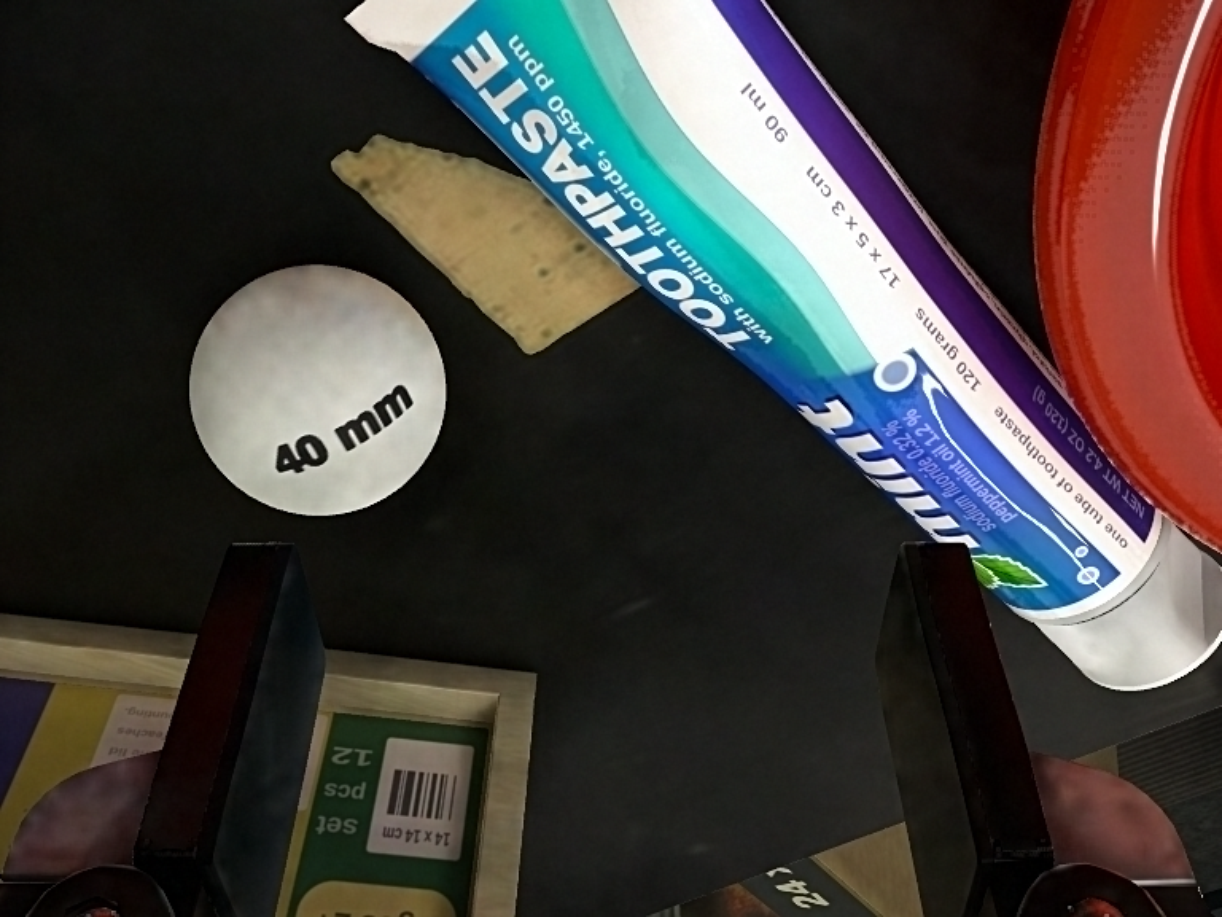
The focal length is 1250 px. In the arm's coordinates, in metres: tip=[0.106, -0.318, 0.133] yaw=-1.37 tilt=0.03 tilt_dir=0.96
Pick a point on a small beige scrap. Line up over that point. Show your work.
Small beige scrap: pixel (489, 241)
Going straight down, the gripper lands at: (611, 257)
Offset right in the image ≈ -0.020 m
Offset up in the image ≈ -0.008 m
Image right, in the arm's axes = (cos(yaw), sin(yaw)) = (cos(-1.37), sin(-1.37)) = (0.199, -0.980)
Image up, in the arm's axes = (-sin(yaw), cos(yaw)) = (0.980, 0.199)
Move = offset right * image right + offset up * image up = -0.020 * (0.199, -0.980) + (-0.008) * (0.980, 0.199) = (-0.012, 0.018) m
New position = tip + move = (0.106, -0.318) + (-0.012, 0.018) = (0.094, -0.300) m
Length of the move = sqrt((-0.012)^2 + 0.018^2) = 0.022 m
Lined up before moving (within 0.02 m)? 0.022 >= 0.02, so no
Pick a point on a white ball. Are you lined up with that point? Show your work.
White ball: pixel (338, 409)
Going straight down, the gripper lands at: (611, 257)
Offset right in the image ≈ -0.039 m
Offset up in the image ≈ -0.013 m
Image right, in the arm's axes = (cos(yaw), sin(yaw)) = (cos(-1.37), sin(-1.37)) = (0.199, -0.980)
Image up, in the arm's axes = (-sin(yaw), cos(yaw)) = (0.980, 0.199)
Move = offset right * image right + offset up * image up = -0.039 * (0.199, -0.980) + (-0.013) * (0.980, 0.199) = (-0.021, 0.036) m
New position = tip + move = (0.106, -0.318) + (-0.021, 0.036) = (0.085, -0.282) m
Length of the move = sqrt((-0.021)^2 + 0.036^2) = 0.042 m
Lined up (within 0.02 m)? 0.042 >= 0.02, so no
